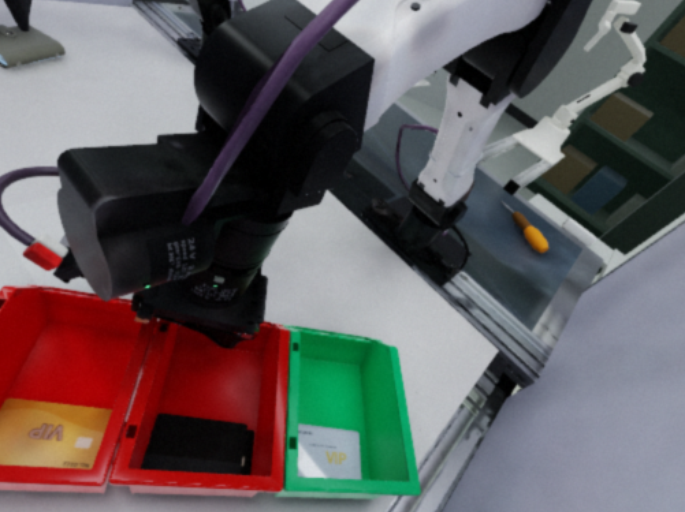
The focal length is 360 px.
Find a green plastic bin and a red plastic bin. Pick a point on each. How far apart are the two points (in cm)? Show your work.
Green plastic bin: pixel (371, 392), depth ≈ 41.2 cm
Red plastic bin: pixel (259, 363), depth ≈ 41.3 cm
Gap across the image ≈ 13.2 cm
Depth gap = 41.3 − 41.2 = 0.1 cm
Straight-line distance = √(gap across the image² + depth gap²) = √(13.2² + 0.1²) = 13.2 cm
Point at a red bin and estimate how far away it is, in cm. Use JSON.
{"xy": [78, 359], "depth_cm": 35.2}
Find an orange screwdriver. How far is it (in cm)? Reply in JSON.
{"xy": [540, 246], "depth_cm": 77.3}
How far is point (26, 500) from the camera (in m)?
0.281
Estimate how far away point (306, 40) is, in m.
0.139
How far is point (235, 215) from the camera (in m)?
0.200
